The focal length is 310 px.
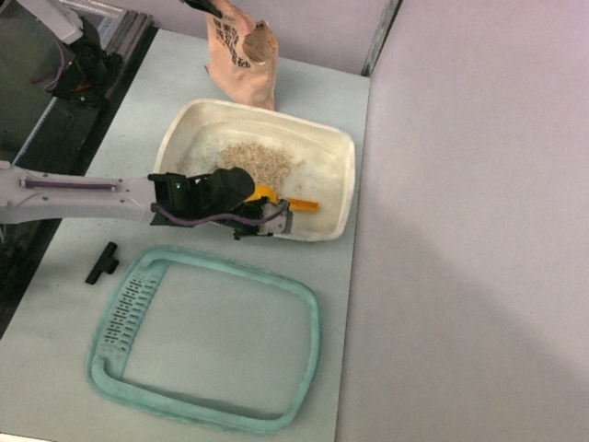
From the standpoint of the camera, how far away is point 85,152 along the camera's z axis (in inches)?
32.43

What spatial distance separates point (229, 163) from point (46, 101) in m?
0.53

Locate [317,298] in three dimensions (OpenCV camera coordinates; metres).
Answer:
(0.054, 0.185, 0.739)

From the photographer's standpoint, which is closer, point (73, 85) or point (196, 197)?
point (196, 197)

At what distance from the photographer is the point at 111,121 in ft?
2.85

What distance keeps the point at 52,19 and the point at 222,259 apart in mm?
662

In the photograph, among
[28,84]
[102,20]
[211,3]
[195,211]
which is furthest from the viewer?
[102,20]

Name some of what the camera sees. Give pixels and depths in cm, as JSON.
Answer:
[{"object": "black bag clip", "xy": [102, 262], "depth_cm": 69.5}]

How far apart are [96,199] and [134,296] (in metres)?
0.33

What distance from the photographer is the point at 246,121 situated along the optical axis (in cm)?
84.9

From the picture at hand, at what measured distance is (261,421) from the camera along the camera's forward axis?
0.58 metres

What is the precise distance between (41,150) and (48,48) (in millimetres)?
365

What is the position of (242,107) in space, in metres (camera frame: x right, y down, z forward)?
(-0.136, -0.297, 0.811)

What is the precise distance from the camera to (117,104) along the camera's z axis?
893 mm

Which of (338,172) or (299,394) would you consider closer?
(299,394)

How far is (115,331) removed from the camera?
648 millimetres

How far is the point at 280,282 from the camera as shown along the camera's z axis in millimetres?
686

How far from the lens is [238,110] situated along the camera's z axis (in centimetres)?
82.2
